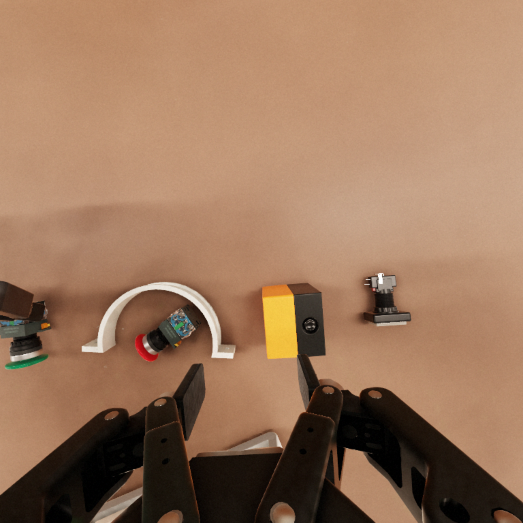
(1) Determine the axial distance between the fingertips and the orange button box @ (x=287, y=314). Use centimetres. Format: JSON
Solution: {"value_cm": 9.9}
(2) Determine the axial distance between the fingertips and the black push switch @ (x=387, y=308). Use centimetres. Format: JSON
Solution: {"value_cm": 14.9}
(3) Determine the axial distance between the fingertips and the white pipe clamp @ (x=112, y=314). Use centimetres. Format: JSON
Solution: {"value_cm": 15.7}
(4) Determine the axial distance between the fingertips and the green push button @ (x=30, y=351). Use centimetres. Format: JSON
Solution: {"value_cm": 13.6}
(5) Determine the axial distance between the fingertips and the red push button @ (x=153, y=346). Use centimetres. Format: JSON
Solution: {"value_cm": 14.5}
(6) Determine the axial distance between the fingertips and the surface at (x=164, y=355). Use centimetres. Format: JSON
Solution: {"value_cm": 17.8}
